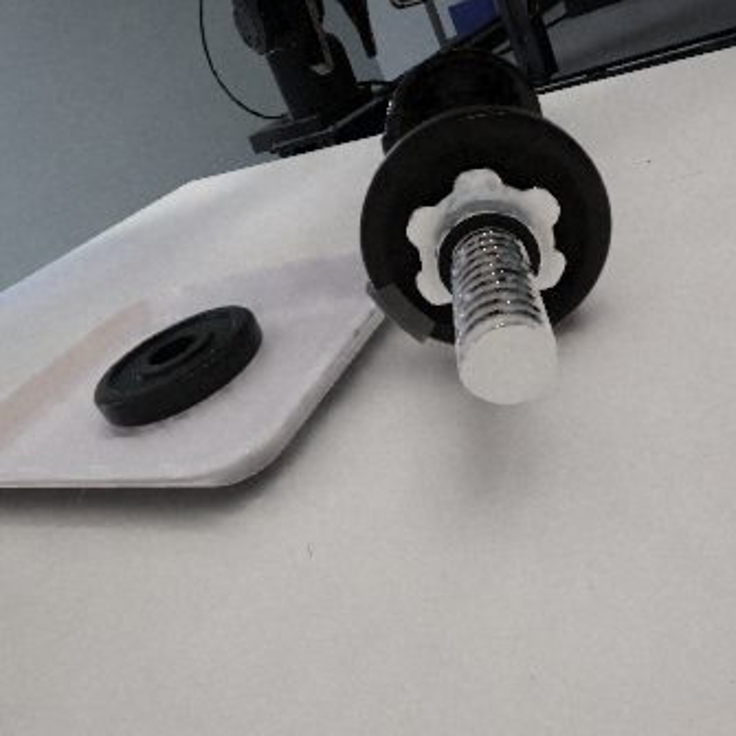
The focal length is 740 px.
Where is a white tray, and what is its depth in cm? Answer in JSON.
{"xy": [14, 449], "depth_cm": 41.6}
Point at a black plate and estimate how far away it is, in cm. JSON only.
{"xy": [135, 389], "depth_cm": 37.6}
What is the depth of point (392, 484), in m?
0.251
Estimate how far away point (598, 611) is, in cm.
17.5
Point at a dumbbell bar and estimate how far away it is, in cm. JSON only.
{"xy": [486, 330], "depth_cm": 18.9}
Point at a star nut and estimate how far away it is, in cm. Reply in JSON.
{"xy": [526, 218], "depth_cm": 25.7}
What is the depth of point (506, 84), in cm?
43.0
